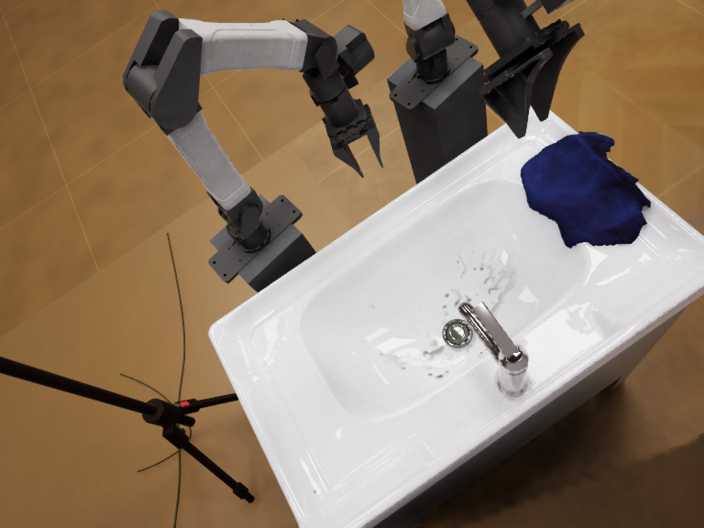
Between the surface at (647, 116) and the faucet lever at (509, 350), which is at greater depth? surface at (647, 116)
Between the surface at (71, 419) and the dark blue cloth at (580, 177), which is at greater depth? surface at (71, 419)
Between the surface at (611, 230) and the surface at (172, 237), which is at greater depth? surface at (172, 237)
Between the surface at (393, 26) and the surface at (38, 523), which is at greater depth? surface at (393, 26)
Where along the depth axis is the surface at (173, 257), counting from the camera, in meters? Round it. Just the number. 2.0
